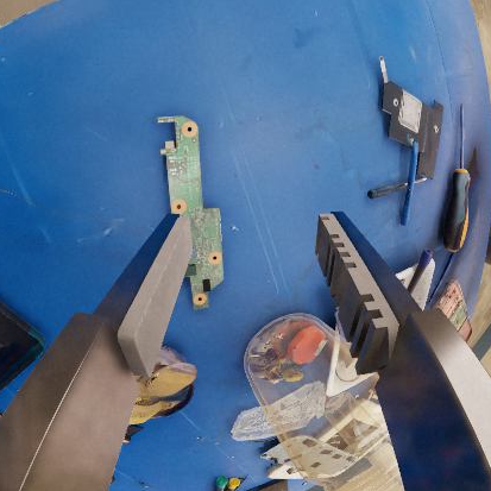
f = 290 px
**Question:** how far up or down should you move the gripper, in its own frame, to line up on the black flat plate at (411,120) (mm)?
**Answer:** up: 29mm

**Question:** how far up or down should you move the gripper, in its own frame, to line up on the spot at (297,264) (mm)?
**Answer:** down: 75mm

**Question:** how far up or down should you move the gripper, in its own frame, to line up on the spot at (369,60) (mm)?
**Answer:** up: 71mm

